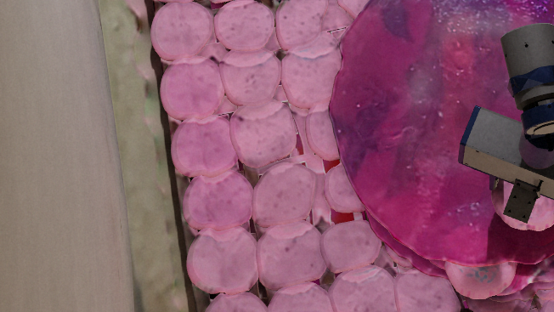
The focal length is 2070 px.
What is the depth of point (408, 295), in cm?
228.3
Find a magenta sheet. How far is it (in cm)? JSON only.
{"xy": [533, 272], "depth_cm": 227.7}
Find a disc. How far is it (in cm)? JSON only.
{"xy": [216, 272], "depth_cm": 228.6}
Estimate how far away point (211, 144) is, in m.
2.337
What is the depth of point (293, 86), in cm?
235.7
